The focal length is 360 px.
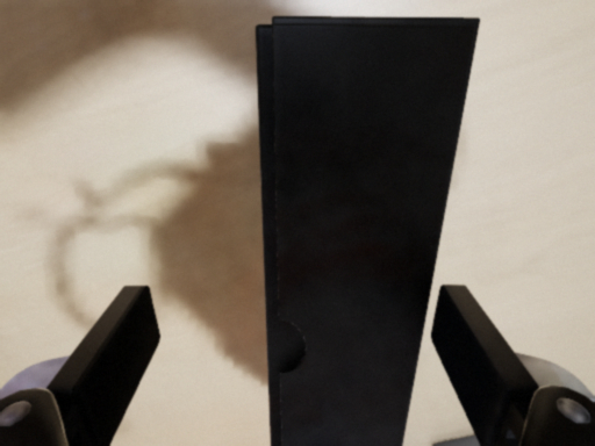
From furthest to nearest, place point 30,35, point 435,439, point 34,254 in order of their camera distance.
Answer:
point 435,439 → point 34,254 → point 30,35

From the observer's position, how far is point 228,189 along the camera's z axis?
249 millimetres

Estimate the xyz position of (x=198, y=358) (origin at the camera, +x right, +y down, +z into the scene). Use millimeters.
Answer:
(-88, 120, 314)

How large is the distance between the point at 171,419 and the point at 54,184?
24.6cm

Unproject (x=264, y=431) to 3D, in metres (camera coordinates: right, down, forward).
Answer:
(-0.033, 0.206, 0.351)

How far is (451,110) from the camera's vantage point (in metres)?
0.087

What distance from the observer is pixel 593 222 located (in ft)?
0.825

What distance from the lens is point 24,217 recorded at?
0.863ft

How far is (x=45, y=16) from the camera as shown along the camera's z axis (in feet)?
0.686

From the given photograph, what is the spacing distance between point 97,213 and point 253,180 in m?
0.119

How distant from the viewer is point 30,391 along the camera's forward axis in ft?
0.217

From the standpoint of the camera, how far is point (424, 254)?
4.05 inches

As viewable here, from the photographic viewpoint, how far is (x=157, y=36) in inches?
8.33

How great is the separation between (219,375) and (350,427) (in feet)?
0.719

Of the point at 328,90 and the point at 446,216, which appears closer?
the point at 328,90

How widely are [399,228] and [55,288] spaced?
11.74 inches

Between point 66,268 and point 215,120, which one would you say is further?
point 66,268

